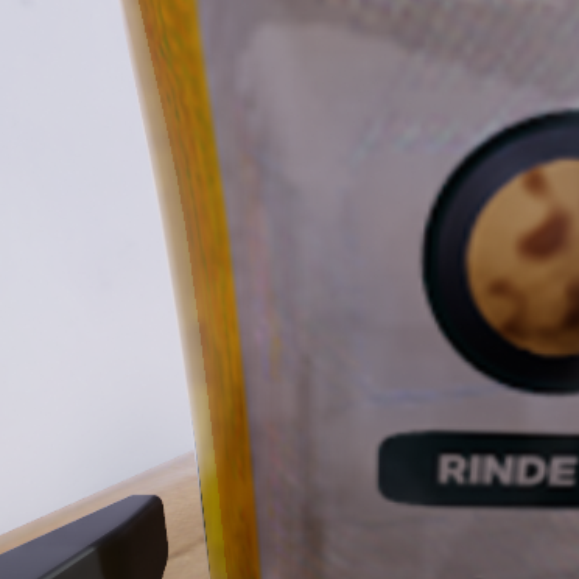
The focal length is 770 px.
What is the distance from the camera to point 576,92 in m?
0.07

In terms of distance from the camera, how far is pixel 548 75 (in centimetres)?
6.7

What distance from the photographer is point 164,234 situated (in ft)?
0.28

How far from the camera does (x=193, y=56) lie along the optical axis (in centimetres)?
7.1

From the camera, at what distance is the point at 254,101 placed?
0.232 feet

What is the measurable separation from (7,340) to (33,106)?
0.07m

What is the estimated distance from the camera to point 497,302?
0.240 feet

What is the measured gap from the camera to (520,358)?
7.5 centimetres

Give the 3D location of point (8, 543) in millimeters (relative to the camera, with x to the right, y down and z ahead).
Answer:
(-96, 88, 271)

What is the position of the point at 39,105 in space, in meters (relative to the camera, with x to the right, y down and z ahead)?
(-0.077, -0.057, 0.260)

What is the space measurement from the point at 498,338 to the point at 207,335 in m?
0.03

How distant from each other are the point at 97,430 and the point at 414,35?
0.25 metres

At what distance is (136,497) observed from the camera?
4.25 inches

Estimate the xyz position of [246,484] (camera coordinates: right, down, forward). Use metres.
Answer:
(-0.005, 0.022, 0.086)

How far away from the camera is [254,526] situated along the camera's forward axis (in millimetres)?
87
